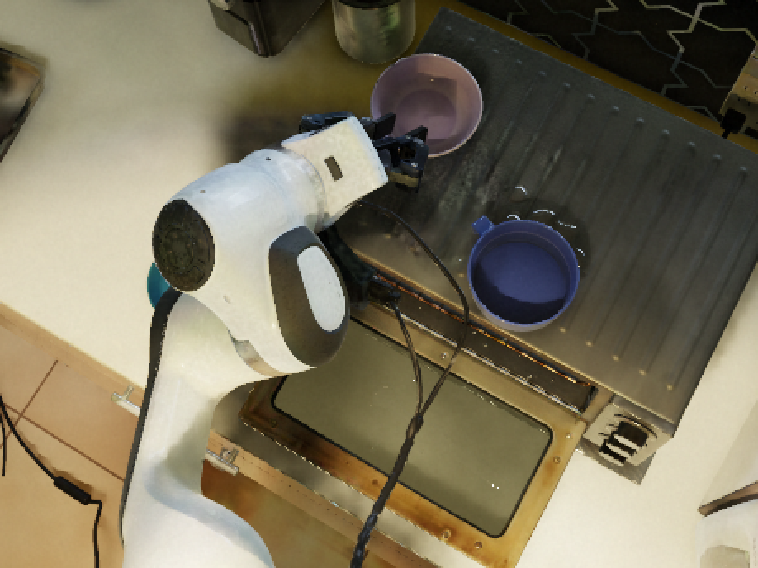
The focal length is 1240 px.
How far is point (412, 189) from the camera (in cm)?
113.9
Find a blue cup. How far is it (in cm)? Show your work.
Location: (534, 289)
Edges: (467, 271), (579, 279)
Apparent size = √((579 - 467)² + (279 - 271)²) = 112 px
Real size ≈ 10.9 cm
Depth = focal length × real size / apparent size = 1240 × 10.9 / 112 = 120.7 cm
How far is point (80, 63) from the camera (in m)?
1.682
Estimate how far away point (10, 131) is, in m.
1.620
